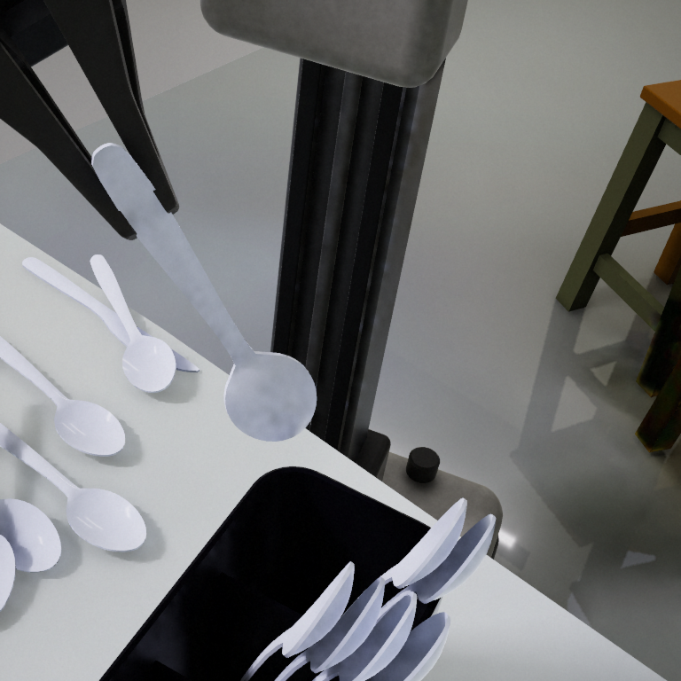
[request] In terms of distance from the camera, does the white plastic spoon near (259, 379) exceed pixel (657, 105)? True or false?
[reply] false
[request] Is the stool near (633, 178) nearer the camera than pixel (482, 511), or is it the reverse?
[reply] pixel (482, 511)
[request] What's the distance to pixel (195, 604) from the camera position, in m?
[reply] 0.375
